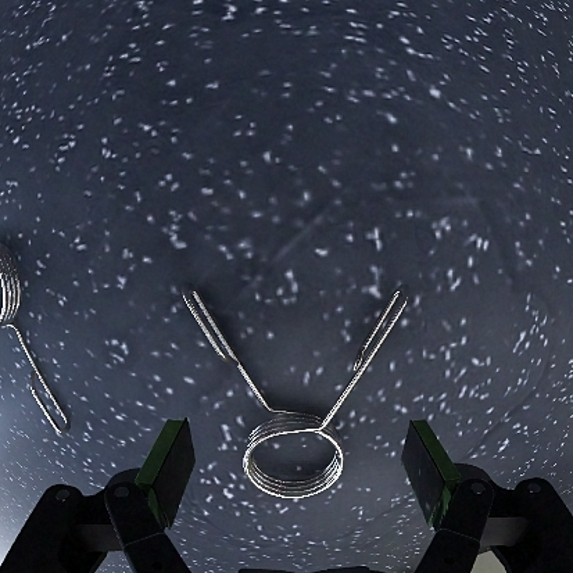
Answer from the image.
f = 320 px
Please tell me the depth of the point at (533,522) as seen from the camera. [inches]

Around 1.9 inches

In this picture, how far from the camera is the point at (97,563), in inches?

Around 2.3 inches

Farther one, the point at (437,455) or the point at (297,412)?

The point at (297,412)

The point at (111,545) — depth, in inches?

Around 2.4 inches

At what distance from the camera does the point at (296,418) appear, in inches?

Around 6.3 inches

Could you estimate how far the point at (304,477) is from the camera, in inches?

Around 6.9 inches

